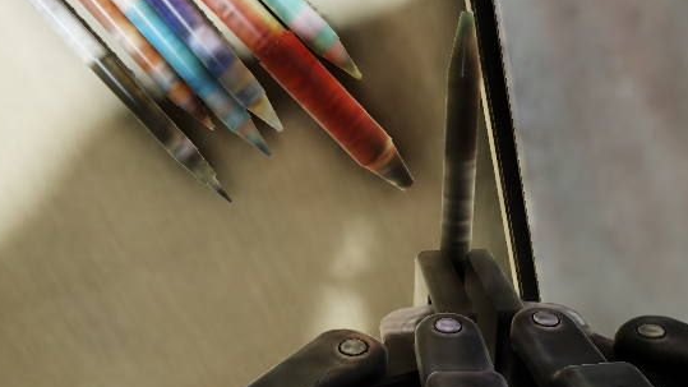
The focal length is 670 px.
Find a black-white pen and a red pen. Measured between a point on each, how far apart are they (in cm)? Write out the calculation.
Black-white pen: at (157, 123), depth ~ 21.1 cm
Red pen: at (285, 58), depth ~ 19.9 cm
Difference across the image ~ 4.5 cm
Depth difference = 21.1 - 19.9 = 1.2 cm
Straight-line distance = sqrt(difference across the image**2 + depth difference**2) = sqrt(4.5**2 + 1.2**2) = 4.7 cm
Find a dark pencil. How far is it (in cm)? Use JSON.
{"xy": [458, 244], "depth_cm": 16.2}
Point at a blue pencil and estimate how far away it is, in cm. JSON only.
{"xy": [209, 91], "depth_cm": 20.7}
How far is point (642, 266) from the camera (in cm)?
21.6
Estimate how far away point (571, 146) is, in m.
0.201
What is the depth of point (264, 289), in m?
0.240
